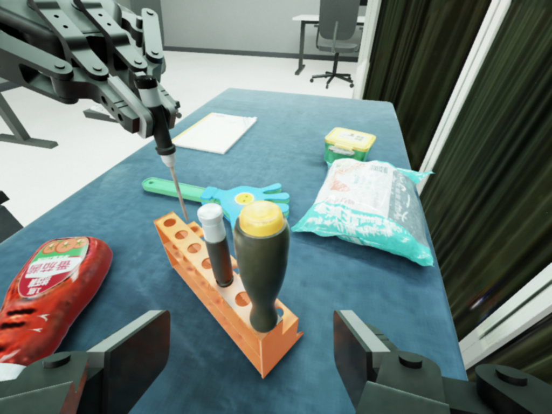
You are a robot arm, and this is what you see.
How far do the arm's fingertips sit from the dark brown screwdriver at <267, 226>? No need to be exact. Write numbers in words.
two inches
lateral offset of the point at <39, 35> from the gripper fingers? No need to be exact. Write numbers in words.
left by five inches
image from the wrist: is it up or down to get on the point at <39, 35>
up
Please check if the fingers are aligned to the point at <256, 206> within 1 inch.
no
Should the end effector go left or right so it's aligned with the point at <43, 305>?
left
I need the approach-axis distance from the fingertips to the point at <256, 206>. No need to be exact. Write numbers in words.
one inch
